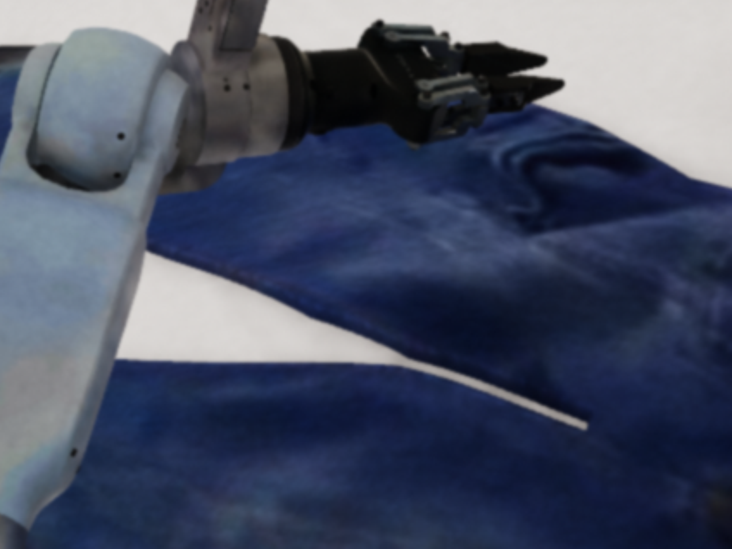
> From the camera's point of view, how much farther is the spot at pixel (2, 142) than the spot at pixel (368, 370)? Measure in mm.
The spot at pixel (2, 142) is 300 mm farther back.
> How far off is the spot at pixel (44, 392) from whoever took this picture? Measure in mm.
The spot at pixel (44, 392) sits about 930 mm away.
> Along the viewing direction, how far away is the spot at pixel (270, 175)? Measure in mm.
1319 mm.
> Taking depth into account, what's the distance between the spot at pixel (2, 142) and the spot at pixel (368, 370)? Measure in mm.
Best guess: 464 mm.
